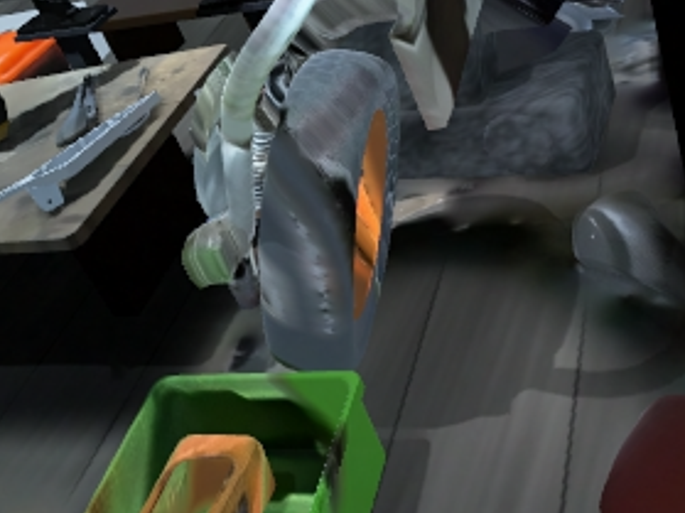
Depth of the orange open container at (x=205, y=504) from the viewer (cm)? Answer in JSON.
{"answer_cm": 105}

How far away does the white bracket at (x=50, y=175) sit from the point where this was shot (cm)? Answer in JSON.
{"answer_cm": 115}

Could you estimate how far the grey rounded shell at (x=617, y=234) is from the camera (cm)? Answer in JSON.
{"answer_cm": 109}

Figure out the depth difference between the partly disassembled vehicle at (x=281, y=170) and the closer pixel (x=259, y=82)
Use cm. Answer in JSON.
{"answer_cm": 12}

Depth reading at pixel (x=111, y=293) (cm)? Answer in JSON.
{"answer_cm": 135}

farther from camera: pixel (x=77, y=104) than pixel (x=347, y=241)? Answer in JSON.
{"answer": true}

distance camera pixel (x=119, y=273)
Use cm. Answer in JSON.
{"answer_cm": 133}

